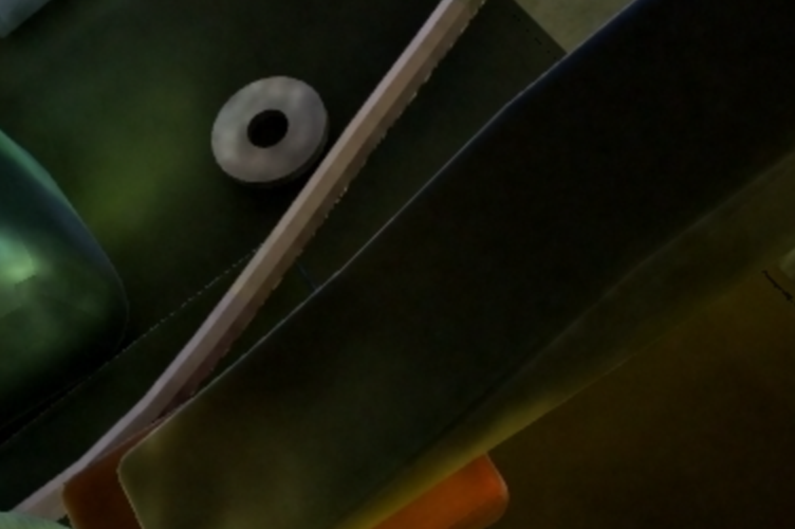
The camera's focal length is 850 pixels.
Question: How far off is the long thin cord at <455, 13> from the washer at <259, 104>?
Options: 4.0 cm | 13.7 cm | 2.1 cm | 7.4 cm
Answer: 4.0 cm

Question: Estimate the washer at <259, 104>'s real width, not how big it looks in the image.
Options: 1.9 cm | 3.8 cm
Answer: 1.9 cm

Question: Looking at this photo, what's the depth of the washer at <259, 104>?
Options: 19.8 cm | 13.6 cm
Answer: 13.6 cm

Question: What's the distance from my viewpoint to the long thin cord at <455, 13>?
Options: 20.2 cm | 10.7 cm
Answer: 10.7 cm

